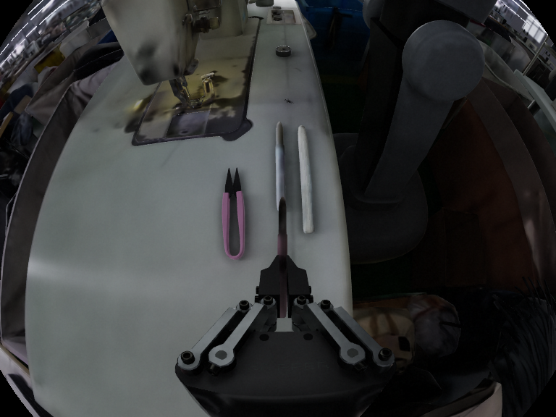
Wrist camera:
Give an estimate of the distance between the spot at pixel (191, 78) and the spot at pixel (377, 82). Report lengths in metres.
0.373m

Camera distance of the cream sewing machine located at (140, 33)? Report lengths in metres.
0.150m

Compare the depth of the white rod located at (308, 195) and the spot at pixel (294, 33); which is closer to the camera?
The white rod located at (308, 195)

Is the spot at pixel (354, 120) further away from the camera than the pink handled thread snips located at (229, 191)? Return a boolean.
True

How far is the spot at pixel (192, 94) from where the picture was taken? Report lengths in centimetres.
32.0cm

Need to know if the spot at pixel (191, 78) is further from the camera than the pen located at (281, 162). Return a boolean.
True

